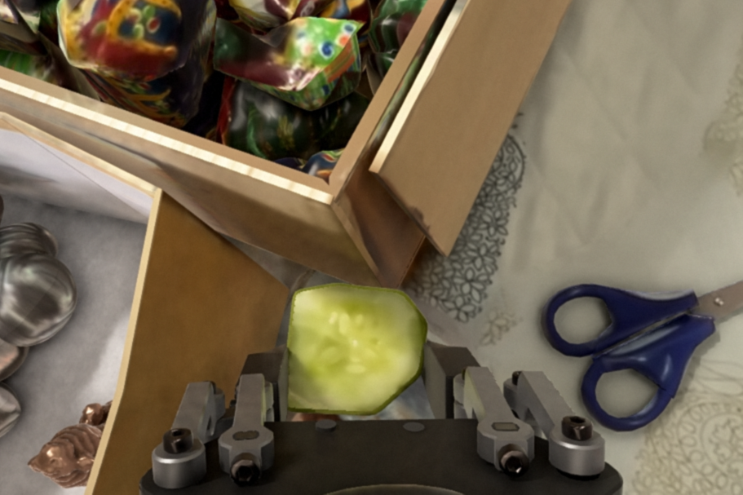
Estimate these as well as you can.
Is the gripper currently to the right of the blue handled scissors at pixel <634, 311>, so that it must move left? No.
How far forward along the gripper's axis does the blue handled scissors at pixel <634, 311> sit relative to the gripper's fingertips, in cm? 5.2
